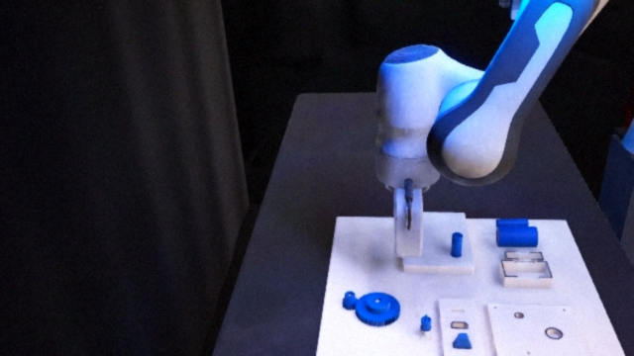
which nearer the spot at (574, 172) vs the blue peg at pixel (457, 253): the blue peg at pixel (457, 253)
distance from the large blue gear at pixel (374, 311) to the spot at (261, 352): 16.2 centimeters
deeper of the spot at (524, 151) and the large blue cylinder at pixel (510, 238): the spot at (524, 151)
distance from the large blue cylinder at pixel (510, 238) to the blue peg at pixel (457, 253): 9.3 centimeters
